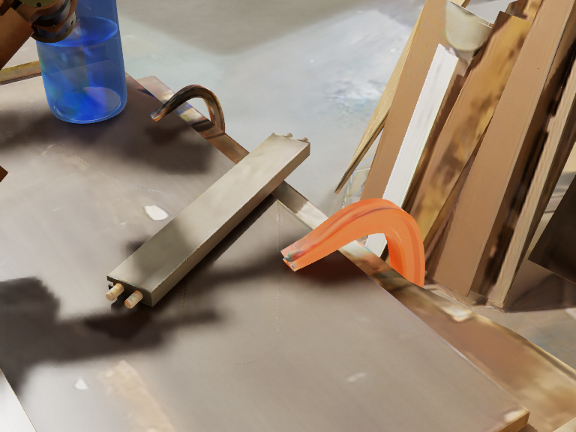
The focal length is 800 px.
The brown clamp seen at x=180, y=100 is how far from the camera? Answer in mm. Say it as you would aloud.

Nine hundred thirty-two millimetres

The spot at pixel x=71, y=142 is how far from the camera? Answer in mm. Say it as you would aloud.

Eight hundred eighty-nine millimetres

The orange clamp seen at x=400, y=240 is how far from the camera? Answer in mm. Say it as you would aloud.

Seven hundred fifty-six millimetres

